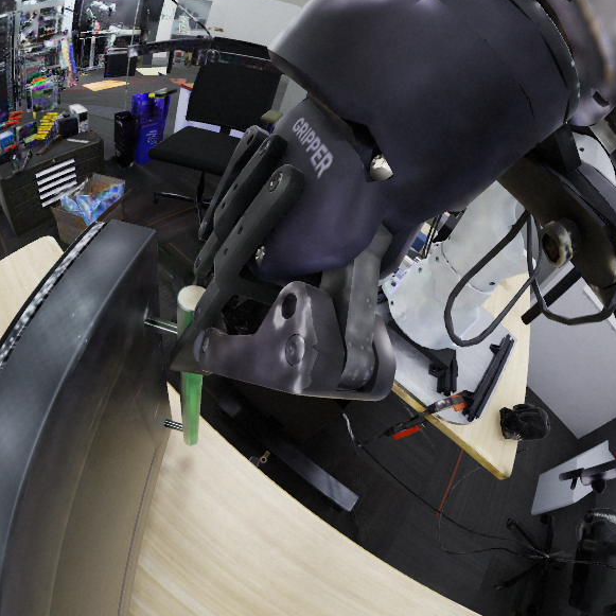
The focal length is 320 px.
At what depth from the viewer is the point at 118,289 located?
0.096m

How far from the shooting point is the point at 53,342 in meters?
0.074

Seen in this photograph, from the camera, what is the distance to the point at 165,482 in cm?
25.8

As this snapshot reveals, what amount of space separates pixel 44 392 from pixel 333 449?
131.3 centimetres

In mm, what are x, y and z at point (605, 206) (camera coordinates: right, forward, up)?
(99, 68, 36)

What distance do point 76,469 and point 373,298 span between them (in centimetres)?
11.4

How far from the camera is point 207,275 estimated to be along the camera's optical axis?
5.15 inches

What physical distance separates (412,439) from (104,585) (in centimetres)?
150.4

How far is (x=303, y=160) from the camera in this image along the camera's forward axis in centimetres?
8.3

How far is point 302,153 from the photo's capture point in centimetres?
8.5

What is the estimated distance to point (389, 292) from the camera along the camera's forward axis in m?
0.554

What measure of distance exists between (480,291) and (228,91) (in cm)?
181.2

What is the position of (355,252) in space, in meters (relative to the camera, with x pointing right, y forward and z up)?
(0.010, 0.066, 0.012)

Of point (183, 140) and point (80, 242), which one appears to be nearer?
point (80, 242)

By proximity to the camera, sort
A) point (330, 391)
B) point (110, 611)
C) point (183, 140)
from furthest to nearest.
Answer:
point (183, 140), point (110, 611), point (330, 391)

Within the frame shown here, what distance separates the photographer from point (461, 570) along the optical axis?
975 millimetres

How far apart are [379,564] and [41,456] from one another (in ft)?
1.159

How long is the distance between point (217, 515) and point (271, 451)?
0.899 meters

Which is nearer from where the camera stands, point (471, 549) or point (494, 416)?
point (494, 416)

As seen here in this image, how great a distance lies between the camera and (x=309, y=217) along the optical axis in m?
0.073

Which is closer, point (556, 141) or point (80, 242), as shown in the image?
point (556, 141)

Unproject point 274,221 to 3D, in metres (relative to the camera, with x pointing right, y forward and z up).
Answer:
(-0.009, 0.082, 0.023)

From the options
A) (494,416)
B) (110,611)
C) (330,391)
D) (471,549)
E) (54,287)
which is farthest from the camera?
(471,549)
